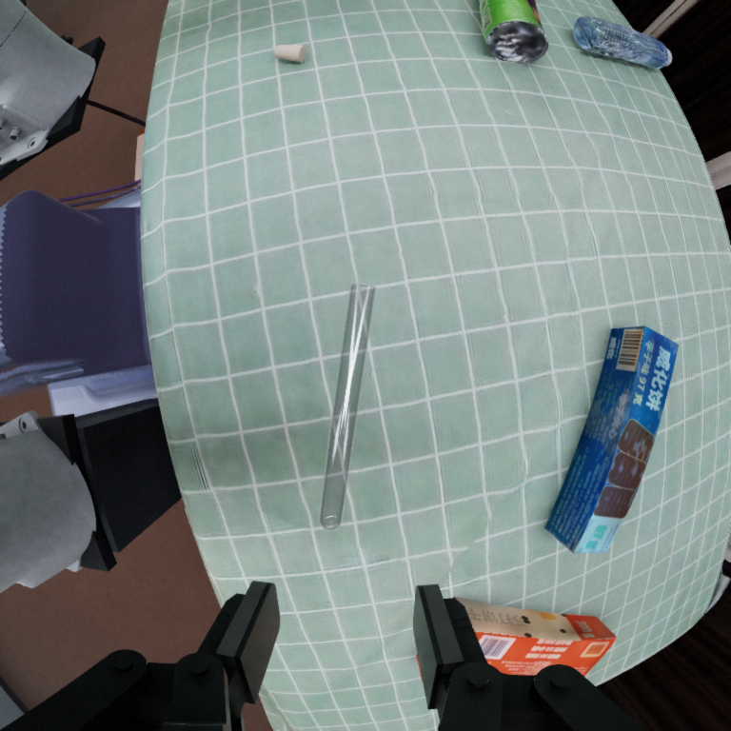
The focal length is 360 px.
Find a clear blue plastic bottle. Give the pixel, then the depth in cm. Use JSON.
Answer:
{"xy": [586, 38], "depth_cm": 24.4}

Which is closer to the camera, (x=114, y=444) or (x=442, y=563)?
(x=442, y=563)

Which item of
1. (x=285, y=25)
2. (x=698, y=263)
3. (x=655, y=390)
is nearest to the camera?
(x=655, y=390)

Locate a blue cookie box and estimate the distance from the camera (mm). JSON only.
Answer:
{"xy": [616, 402], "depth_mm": 251}

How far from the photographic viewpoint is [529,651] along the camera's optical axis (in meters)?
0.250

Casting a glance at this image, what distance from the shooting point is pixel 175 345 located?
26.5cm

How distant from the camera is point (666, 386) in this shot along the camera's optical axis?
238 millimetres

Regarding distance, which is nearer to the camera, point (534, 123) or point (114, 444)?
point (534, 123)

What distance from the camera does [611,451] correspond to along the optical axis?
240 millimetres

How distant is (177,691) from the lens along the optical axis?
0.046m

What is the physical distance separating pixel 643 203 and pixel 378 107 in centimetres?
29.6

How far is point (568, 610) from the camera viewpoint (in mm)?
295

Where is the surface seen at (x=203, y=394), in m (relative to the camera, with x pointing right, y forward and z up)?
(-0.133, 0.272, -0.024)

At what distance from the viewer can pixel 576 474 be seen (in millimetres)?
272

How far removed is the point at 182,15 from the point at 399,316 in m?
0.484

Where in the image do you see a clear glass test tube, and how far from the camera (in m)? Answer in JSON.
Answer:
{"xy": [351, 393], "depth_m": 0.258}

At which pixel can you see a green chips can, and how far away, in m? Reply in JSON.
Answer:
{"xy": [525, 36], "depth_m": 0.222}

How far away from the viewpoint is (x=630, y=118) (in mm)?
272

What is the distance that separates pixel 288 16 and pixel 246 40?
0.189ft

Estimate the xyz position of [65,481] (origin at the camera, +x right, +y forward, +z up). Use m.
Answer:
(-0.286, 0.243, -0.110)

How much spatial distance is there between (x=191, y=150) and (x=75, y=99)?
22.0 centimetres
